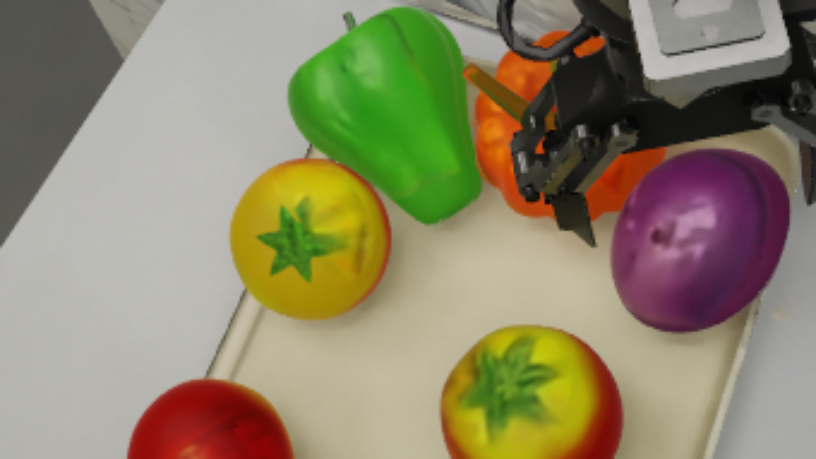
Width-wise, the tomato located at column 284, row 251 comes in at 72 millimeters.
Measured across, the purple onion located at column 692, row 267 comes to 72 millimeters.
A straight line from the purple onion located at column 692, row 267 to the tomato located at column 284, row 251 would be 173 millimeters long.
